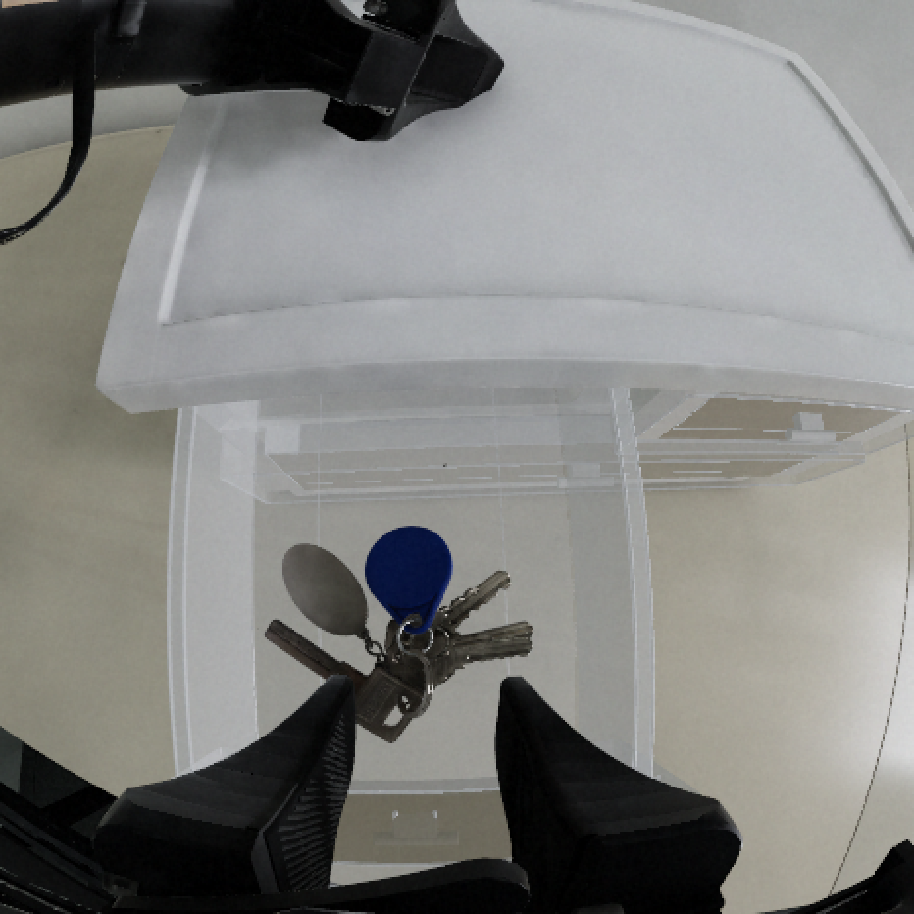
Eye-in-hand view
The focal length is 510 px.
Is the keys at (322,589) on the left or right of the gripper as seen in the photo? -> left
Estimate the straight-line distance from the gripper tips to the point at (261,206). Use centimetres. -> 15.3 centimetres
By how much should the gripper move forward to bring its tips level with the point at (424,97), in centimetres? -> 4.9 centimetres
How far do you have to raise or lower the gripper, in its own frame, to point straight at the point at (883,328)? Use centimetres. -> up by 11.1 centimetres
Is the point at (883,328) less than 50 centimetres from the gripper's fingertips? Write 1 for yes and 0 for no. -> 1
